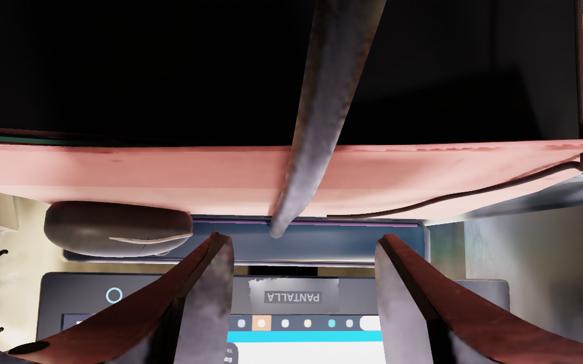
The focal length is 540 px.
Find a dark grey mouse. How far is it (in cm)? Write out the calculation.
Pixel: (135, 235)
Endpoints: (43, 225), (191, 235)
Size in the image = sqrt((191 - 43)^2 + (235 - 225)^2) = 148 px
Real size ≈ 9.1 cm
Depth = focal length * real size / size in the image = 540 * 9.1 / 148 = 33.2 cm
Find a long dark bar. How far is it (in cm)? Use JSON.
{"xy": [347, 41], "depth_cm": 9.3}
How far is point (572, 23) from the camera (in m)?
0.243
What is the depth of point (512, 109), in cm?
22.9
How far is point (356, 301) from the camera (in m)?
0.505
